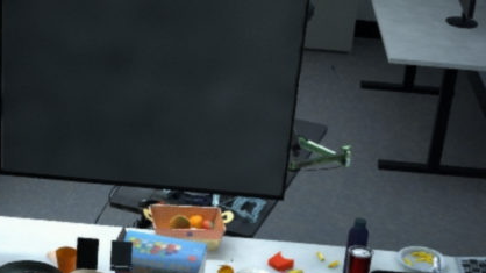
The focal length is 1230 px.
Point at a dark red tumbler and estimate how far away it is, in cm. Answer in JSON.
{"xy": [356, 264], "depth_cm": 433.4}
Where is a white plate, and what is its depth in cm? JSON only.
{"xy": [407, 254], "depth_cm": 465.5}
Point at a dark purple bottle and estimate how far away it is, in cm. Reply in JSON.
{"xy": [357, 237], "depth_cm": 439.3}
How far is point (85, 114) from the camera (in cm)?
377.0
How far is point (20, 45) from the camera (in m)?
3.67
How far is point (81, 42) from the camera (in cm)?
366.0
